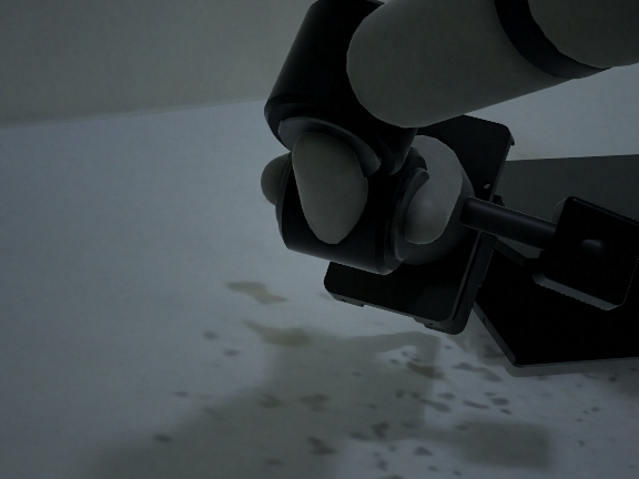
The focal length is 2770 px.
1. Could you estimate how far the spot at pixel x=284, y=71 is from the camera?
About 1.17m.
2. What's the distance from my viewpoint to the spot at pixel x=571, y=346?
About 1.42m.
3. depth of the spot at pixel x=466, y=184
About 1.29m.
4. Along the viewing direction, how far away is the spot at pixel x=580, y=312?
About 1.45m.
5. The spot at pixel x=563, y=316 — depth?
About 1.45m.
